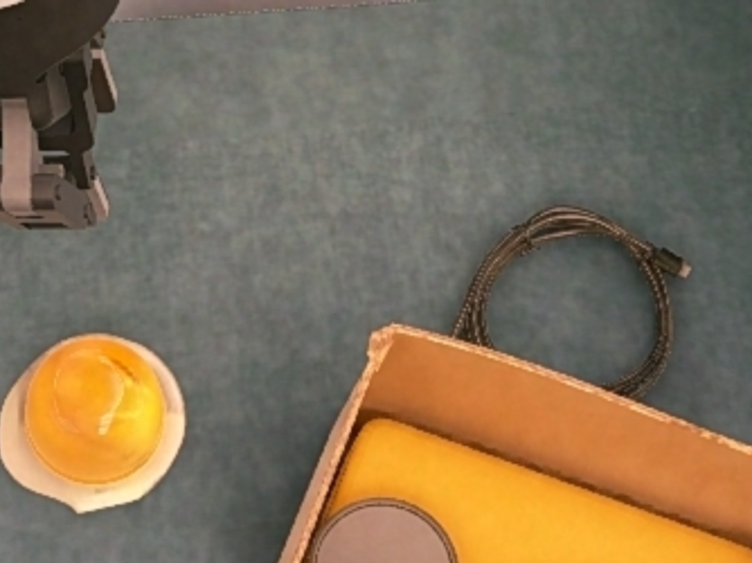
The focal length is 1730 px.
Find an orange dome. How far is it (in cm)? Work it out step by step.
Position in the image: (88, 429)
Opposite edges: (15, 382), (172, 461)
Apparent span = √((172 - 15)² + (461 - 382)²) = 176 px
Actual span ≈ 9.3 cm
Depth = focal length · actual span / apparent span = 1730 · 9.3 / 176 = 91.4 cm
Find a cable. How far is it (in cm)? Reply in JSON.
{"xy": [642, 255], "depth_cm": 93.8}
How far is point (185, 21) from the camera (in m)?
0.97
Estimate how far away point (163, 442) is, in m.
0.91
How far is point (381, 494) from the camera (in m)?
0.83
